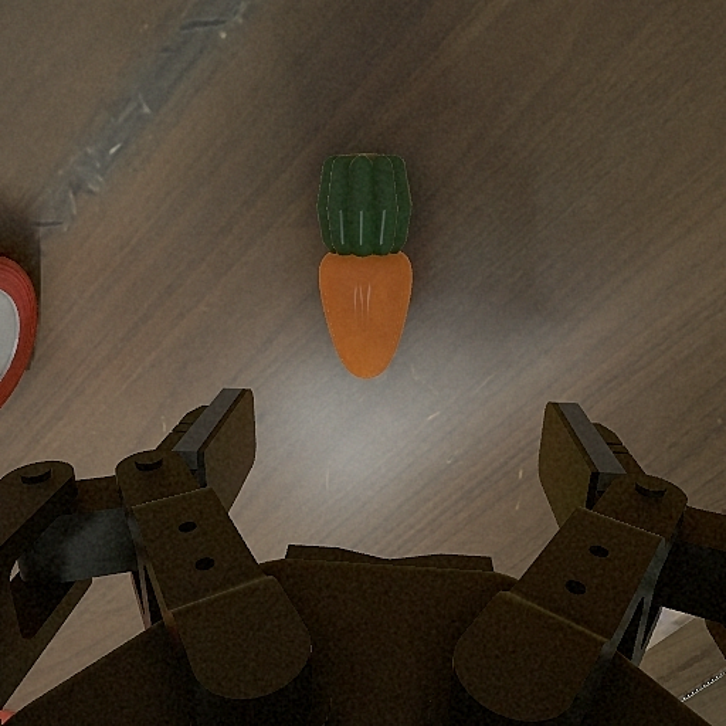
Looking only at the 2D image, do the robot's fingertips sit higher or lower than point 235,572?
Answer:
Higher
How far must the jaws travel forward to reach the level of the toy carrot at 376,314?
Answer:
8.5 centimeters
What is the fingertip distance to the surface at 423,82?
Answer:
15.6 centimeters
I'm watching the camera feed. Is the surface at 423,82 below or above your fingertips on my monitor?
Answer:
Above
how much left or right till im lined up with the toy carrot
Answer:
Left: 1.0 centimeters
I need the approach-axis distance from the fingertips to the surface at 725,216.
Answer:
12.1 centimeters
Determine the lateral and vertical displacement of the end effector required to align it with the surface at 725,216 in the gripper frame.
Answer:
Right: 13.4 centimeters, up: 4.4 centimeters
